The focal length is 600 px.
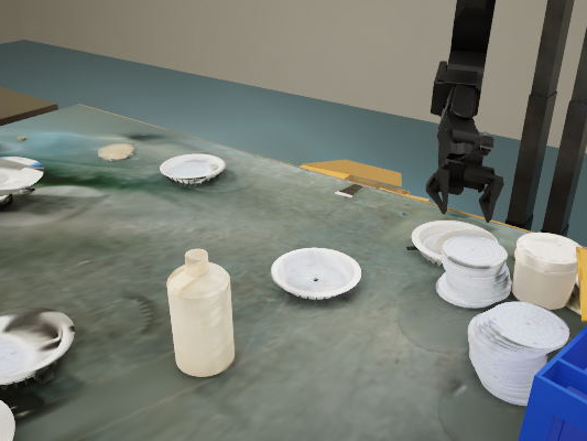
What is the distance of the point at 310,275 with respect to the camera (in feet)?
3.731

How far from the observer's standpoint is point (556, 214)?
5.081 feet

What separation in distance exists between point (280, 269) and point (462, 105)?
0.518m

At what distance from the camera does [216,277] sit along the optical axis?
2.824 ft

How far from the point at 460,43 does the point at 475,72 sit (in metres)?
0.095

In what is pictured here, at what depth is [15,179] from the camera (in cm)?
141.3

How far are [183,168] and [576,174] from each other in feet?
3.305

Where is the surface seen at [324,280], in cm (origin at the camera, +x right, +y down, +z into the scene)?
(5.7, 11.2, 112.0)

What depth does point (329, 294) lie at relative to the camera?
3.421 ft

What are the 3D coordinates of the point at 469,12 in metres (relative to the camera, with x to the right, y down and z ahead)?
(0.398, -0.469, 1.367)

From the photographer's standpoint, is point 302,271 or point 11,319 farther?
point 302,271

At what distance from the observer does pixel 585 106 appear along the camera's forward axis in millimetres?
1412

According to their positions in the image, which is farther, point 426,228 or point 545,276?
point 426,228

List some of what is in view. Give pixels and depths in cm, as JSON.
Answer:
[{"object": "led disc", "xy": [526, 319], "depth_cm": 88.5}, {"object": "white housing", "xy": [318, 265], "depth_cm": 116.9}, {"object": "plastic bottle", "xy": [214, 337], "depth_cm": 87.3}, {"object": "white downlight", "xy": [8, 172], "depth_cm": 145.1}, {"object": "white round led board", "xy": [437, 244], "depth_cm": 115.1}]

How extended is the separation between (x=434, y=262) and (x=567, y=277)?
0.251 m

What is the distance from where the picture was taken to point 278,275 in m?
1.099

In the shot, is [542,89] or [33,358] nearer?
[33,358]

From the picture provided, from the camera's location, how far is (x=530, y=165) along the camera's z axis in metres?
1.544
